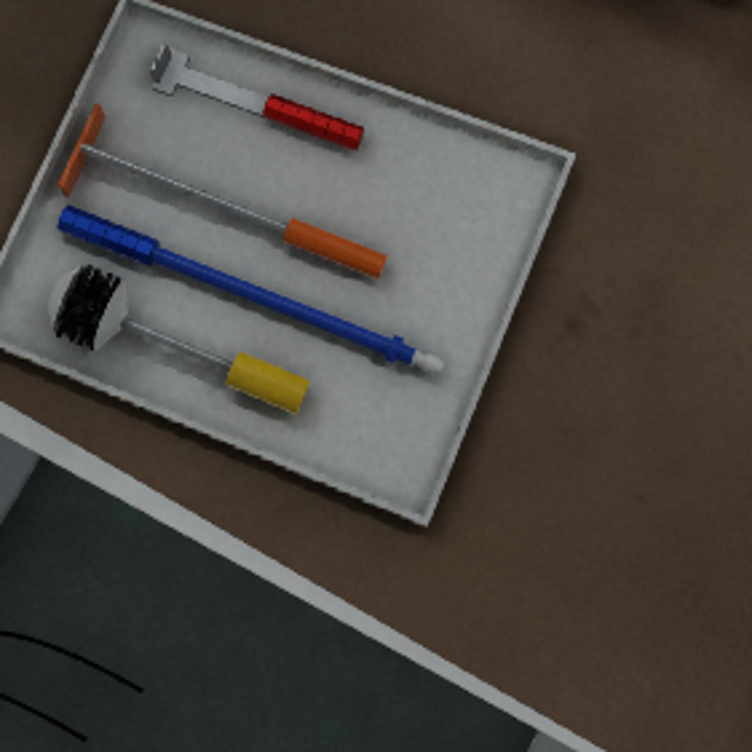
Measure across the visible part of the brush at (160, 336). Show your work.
Physical span ≈ 15.5 cm
Opposite edges: (50, 292), (305, 394)
Apparent span = √((305 - 50)² + (394 - 292)²) = 275 px
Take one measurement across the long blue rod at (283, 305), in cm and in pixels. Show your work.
Physical span ≈ 23.9 cm
Opposite edges: (61, 216), (441, 368)
Apparent span = √((441 - 61)² + (368 - 216)²) = 409 px
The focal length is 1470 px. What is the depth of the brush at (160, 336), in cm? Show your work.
Distance from the camera = focal length · physical span / apparent span = 1470 · 15.5 / 275 = 82.9 cm
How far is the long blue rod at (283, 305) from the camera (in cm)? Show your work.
Distance from the camera = focal length · physical span / apparent span = 1470 · 23.9 / 409 = 85.9 cm
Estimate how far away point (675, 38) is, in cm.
87.7
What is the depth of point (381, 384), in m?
0.842
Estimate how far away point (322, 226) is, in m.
0.868
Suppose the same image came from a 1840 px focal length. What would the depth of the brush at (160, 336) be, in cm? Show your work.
Distance from the camera = focal length · physical span / apparent span = 1840 · 15.5 / 275 = 103.7 cm
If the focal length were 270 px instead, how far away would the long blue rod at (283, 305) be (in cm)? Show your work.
Distance from the camera = focal length · physical span / apparent span = 270 · 23.9 / 409 = 15.8 cm
